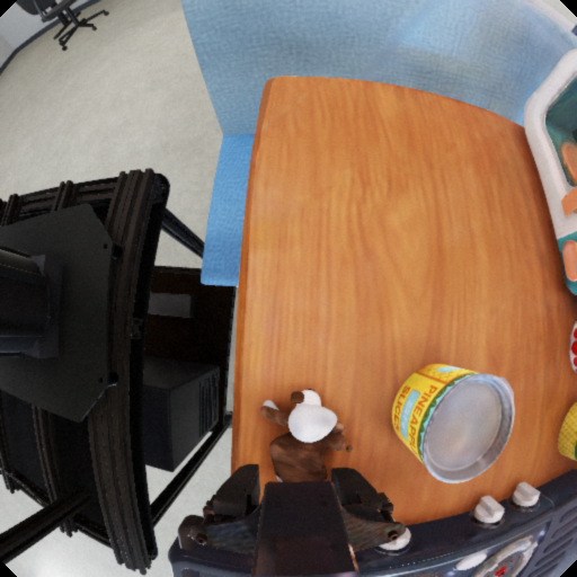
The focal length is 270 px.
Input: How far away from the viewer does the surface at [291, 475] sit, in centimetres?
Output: 15.1 centimetres
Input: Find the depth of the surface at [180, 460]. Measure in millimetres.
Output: 406 millimetres
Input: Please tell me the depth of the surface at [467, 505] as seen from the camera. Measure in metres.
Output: 0.152 metres
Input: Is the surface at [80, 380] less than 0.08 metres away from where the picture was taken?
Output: No
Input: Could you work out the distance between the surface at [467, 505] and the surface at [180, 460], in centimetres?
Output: 45.6 centimetres
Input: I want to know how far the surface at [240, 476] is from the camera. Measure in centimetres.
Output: 13.4 centimetres
